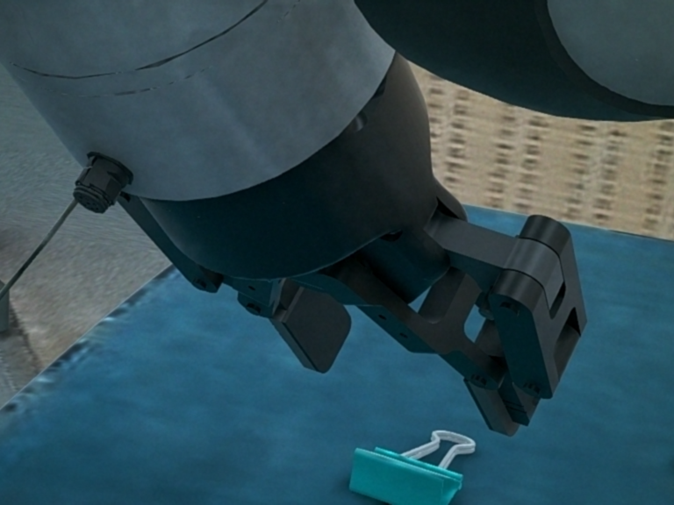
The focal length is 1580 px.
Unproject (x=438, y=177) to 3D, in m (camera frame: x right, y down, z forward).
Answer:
(0.082, -0.061, 1.281)

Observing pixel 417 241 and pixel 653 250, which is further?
pixel 653 250

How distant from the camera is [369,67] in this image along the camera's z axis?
13.42 inches

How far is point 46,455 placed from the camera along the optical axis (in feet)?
1.726

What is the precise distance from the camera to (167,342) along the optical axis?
2.025 feet

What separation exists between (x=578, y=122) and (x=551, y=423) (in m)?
0.687

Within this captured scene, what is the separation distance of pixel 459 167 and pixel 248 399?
72.0 cm

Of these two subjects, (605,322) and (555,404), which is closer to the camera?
(555,404)

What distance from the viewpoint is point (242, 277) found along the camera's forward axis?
15.27 inches

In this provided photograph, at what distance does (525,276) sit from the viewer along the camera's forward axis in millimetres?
388

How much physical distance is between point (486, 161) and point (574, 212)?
0.081m

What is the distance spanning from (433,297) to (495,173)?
0.842 metres

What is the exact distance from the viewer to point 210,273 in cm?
48.1

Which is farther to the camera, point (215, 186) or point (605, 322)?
point (605, 322)

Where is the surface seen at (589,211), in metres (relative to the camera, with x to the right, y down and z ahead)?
(0.201, -0.033, 1.262)

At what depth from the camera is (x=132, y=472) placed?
521mm

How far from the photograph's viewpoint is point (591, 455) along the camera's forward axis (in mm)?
561
